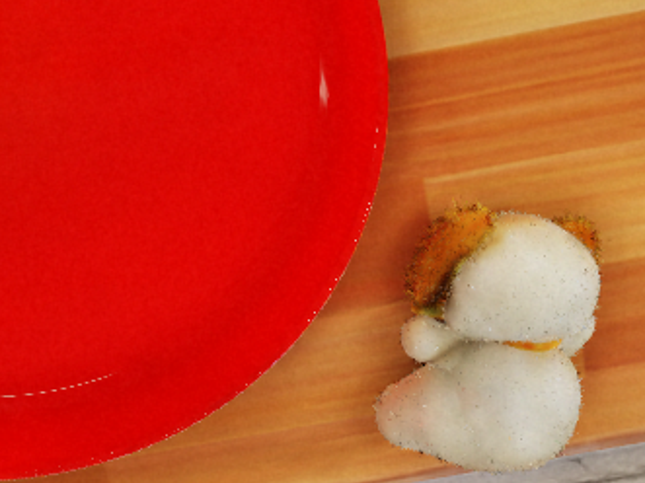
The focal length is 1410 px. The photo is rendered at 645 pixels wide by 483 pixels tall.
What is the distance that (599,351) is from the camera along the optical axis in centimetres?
34.4

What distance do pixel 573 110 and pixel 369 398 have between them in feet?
0.284

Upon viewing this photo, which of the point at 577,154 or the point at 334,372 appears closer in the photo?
the point at 577,154

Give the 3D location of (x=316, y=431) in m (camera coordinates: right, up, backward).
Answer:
(-0.001, -0.047, -0.350)

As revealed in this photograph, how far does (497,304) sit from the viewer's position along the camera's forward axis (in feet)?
0.979

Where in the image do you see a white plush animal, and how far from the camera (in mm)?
[507, 353], 311 mm

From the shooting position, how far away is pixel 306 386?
0.344 metres

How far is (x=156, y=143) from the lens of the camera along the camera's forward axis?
309 millimetres

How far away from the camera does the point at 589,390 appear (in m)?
0.349

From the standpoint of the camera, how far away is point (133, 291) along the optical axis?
1.070 ft

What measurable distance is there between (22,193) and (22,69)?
0.096 feet

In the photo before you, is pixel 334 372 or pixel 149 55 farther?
pixel 334 372

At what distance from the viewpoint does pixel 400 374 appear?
0.344m

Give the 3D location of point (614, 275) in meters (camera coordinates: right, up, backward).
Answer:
(0.069, -0.008, -0.335)

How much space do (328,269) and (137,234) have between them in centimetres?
4.5

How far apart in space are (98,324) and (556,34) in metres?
0.124

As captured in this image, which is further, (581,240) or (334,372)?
(334,372)

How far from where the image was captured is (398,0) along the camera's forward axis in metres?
0.303
